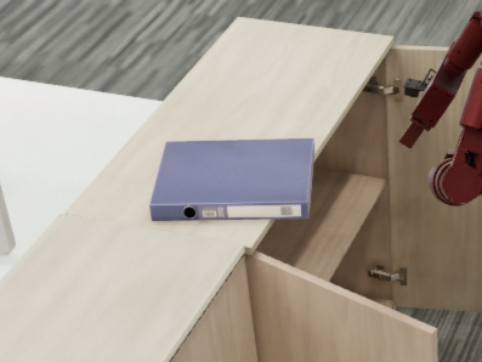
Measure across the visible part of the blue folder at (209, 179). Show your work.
Physical span ≈ 31.8 cm
Endpoints: (155, 181), (311, 178)
Apparent span = √((311 - 155)² + (181 - 178)²) = 156 px
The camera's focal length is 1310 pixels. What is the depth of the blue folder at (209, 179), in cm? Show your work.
Depth = focal length × physical span / apparent span = 1310 × 31.8 / 156 = 267.0 cm
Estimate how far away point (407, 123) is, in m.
3.298
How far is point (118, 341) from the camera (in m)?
2.329
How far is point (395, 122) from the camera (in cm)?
330.2
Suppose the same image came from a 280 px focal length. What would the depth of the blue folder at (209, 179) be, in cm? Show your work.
Depth = focal length × physical span / apparent span = 280 × 31.8 / 156 = 57.1 cm
